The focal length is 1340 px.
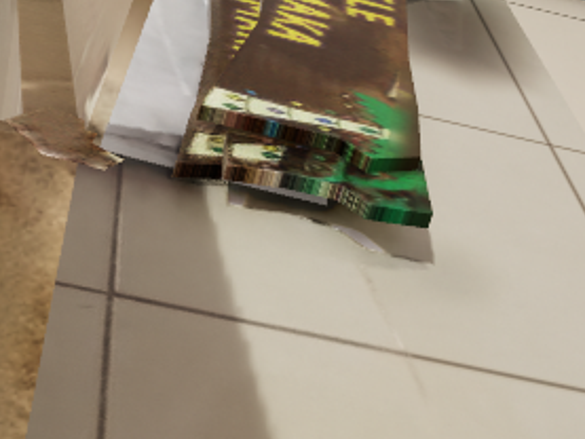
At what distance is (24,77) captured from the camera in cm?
30.6

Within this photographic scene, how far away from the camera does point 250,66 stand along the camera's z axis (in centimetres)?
80.3

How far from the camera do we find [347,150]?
2.465ft

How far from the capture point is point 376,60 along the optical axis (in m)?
0.86

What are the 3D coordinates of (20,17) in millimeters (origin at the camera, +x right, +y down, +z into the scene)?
(-69, -51, 335)

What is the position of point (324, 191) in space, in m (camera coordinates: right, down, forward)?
(0.017, -0.015, 0.734)

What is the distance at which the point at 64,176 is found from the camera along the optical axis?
0.29 metres

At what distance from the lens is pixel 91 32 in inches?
11.97

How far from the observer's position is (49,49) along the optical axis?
12.73 inches

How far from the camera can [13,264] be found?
0.977ft

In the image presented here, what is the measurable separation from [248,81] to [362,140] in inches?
3.10

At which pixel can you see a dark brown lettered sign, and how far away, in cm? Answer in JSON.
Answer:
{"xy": [334, 62], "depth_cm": 84.1}
